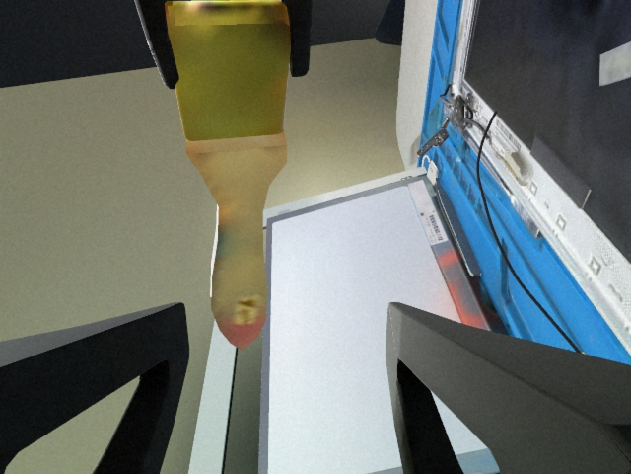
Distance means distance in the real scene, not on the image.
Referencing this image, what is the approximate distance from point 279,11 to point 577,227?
0.571 ft

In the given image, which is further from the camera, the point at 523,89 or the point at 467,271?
the point at 467,271

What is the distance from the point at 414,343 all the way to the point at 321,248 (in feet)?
1.049

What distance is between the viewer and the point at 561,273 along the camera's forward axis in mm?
226

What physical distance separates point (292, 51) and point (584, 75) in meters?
0.157

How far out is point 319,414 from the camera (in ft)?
0.922

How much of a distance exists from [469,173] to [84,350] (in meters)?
0.307

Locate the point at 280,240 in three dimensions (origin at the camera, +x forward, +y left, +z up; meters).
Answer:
(0.426, 0.031, -0.003)

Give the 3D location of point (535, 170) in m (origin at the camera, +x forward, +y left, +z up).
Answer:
(0.243, -0.112, 0.034)

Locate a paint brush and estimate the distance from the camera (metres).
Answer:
(236,40), 0.092 metres

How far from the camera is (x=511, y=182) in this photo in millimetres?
266

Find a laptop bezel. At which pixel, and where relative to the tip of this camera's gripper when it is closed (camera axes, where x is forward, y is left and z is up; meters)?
(204, 447), offset (0.181, 0.061, -0.107)

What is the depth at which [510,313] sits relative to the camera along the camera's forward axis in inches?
10.98

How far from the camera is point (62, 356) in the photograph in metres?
0.058

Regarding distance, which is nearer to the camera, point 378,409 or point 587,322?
point 587,322

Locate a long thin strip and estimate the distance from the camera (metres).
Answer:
[443, 201], 0.379 metres

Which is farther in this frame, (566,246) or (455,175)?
(455,175)

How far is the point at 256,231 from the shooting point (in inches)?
5.23

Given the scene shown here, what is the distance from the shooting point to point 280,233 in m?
0.435

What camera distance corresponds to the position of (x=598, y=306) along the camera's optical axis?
0.191 metres
